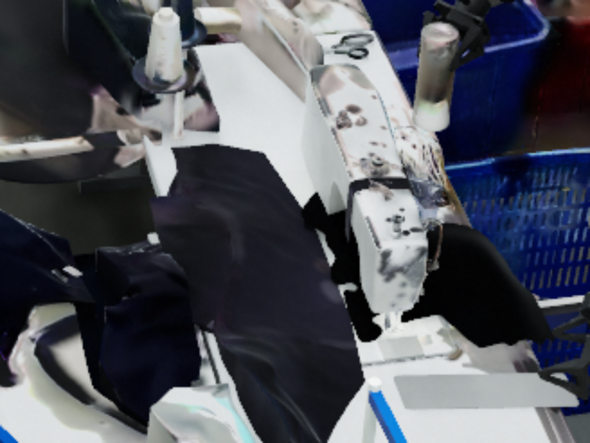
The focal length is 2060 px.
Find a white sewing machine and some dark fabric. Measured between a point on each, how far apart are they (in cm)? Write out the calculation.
White sewing machine: at (342, 96), depth ≈ 358.3 cm
Dark fabric: at (151, 312), depth ≈ 336.9 cm
Offset across the image ≈ 48.0 cm
Depth offset = 358.3 − 336.9 = 21.4 cm
Straight-line distance = √(offset across the image² + depth offset²) = √(48.0² + 21.4²) = 52.6 cm
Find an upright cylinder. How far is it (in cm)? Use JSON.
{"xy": [439, 98], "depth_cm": 361.2}
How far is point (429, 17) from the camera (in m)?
3.607
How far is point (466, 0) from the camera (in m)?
3.553
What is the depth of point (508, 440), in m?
3.234
